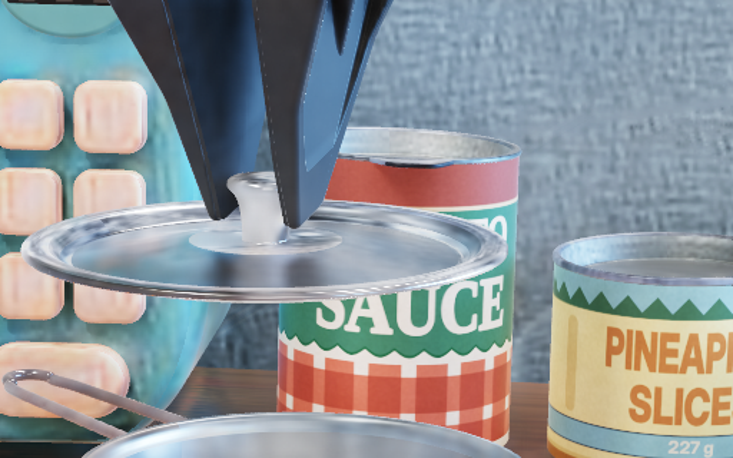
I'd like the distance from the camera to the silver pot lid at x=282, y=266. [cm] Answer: 42.2
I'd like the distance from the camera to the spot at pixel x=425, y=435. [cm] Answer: 50.4
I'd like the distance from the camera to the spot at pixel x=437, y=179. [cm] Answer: 56.4
